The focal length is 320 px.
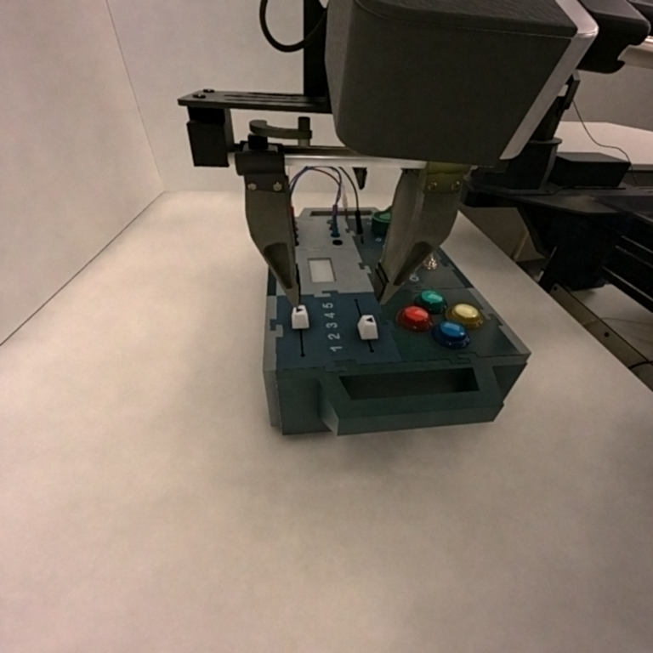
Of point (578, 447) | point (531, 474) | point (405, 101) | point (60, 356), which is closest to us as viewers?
point (405, 101)

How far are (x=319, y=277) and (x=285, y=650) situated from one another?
29.3cm

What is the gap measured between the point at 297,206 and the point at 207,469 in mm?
628

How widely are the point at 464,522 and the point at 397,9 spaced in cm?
28.6

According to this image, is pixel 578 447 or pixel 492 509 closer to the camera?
pixel 492 509

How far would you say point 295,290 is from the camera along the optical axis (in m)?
0.197

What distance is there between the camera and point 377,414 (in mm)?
213

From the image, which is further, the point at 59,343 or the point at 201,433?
the point at 59,343

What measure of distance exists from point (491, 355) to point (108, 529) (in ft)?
1.039

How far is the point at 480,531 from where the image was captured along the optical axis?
9.15 inches

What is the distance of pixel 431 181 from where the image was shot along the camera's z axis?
15.3 centimetres

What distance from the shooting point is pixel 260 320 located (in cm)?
41.5

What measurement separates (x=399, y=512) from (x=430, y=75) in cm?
26.5

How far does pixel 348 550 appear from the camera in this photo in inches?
8.71

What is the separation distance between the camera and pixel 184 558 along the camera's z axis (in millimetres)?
215

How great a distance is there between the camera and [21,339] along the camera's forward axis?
0.374m

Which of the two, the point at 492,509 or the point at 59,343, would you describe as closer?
the point at 492,509

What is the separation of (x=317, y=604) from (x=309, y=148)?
0.270 metres

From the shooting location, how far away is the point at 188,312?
16.65 inches

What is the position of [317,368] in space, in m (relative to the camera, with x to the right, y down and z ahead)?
(-0.007, 0.032, 0.243)

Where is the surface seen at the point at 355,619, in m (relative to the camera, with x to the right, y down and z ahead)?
(0.018, 0.179, 0.194)

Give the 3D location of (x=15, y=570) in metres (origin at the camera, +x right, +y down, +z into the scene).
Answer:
(-0.203, 0.160, 0.207)

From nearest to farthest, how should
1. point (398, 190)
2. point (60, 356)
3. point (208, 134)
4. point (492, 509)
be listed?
point (208, 134) < point (398, 190) < point (492, 509) < point (60, 356)
